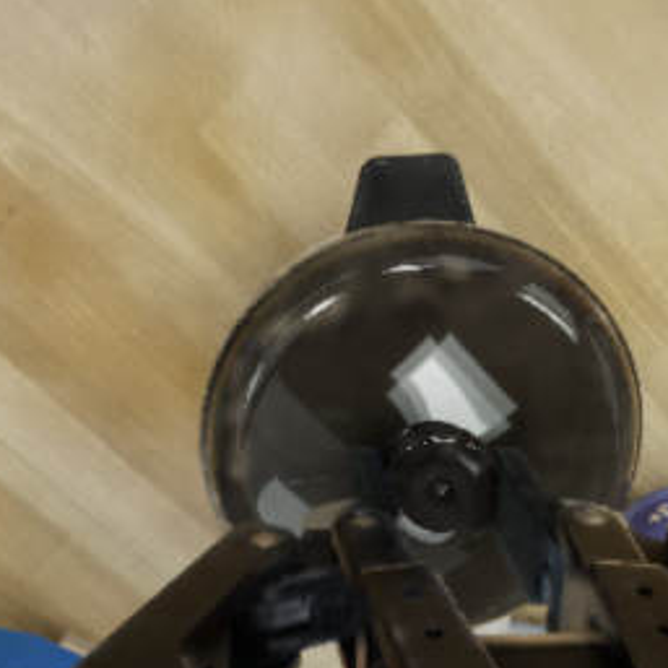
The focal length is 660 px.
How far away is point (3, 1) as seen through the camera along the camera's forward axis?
218 millimetres

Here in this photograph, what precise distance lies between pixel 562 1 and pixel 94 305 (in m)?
0.187

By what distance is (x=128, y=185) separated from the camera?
0.757 feet

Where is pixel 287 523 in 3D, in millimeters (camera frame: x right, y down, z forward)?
(-13, 53, 176)

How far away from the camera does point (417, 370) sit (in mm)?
168

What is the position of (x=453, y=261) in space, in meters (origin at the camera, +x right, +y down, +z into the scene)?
(0.029, -0.016, 0.166)

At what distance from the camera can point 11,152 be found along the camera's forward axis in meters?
0.227

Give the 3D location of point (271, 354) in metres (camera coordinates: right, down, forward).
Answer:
(-0.016, 0.007, 0.168)

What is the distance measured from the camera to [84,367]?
0.797 ft

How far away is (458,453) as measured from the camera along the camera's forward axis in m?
0.157

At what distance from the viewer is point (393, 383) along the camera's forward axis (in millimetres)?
168

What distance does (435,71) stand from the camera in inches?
8.97

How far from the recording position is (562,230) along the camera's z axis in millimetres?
240
